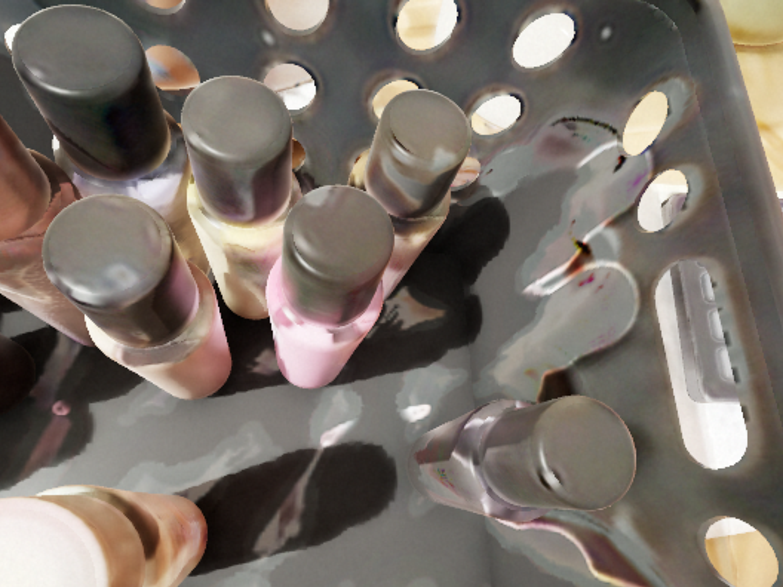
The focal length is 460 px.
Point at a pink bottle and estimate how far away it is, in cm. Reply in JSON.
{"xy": [325, 357], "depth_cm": 12.2}
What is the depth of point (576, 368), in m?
0.135
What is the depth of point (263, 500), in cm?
15.7
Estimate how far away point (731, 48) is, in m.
0.104
